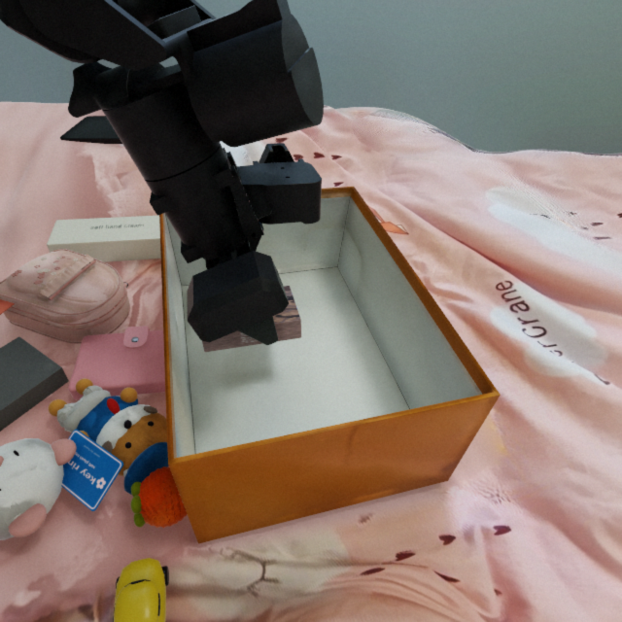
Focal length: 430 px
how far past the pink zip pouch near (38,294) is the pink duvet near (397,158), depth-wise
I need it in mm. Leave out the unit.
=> 279
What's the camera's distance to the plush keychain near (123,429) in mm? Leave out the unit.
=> 323
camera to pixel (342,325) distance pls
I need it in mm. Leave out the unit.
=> 474
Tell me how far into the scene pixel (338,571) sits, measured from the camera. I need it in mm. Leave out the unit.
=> 297
